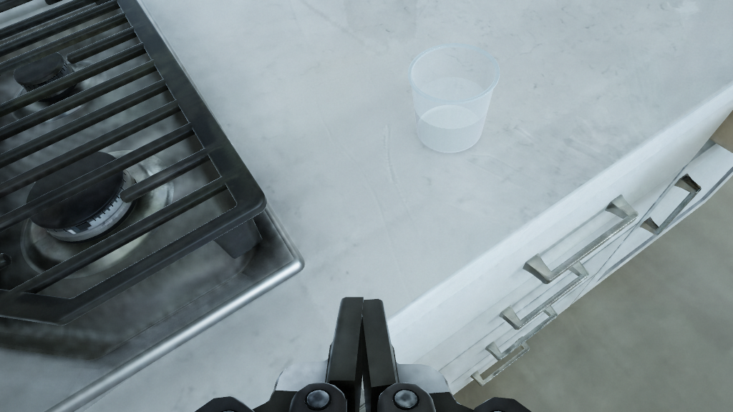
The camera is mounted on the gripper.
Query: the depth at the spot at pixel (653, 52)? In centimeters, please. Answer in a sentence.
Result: It's about 40.4cm away.
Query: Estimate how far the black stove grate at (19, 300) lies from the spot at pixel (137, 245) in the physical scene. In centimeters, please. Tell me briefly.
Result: Straight line: 10.2cm.
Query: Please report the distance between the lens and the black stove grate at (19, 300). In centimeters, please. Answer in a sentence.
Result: The black stove grate at (19, 300) sits about 26.7cm away.
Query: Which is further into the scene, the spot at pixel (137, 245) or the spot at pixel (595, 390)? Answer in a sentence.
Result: My answer is the spot at pixel (595, 390).
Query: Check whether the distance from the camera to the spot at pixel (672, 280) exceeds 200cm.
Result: no
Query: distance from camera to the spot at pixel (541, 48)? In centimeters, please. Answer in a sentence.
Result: The camera is 42.4cm from the spot at pixel (541, 48).
